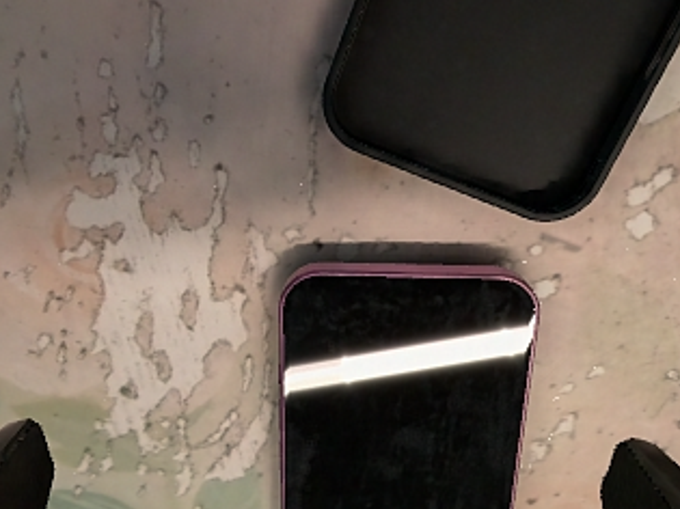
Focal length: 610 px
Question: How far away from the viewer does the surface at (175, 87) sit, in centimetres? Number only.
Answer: 16.0

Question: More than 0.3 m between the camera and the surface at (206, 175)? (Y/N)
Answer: N

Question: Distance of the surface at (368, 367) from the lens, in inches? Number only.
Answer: 6.8

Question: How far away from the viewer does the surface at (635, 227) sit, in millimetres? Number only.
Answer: 172

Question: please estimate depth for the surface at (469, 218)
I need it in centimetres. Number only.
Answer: 17.1

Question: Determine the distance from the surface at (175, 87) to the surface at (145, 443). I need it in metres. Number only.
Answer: 0.112

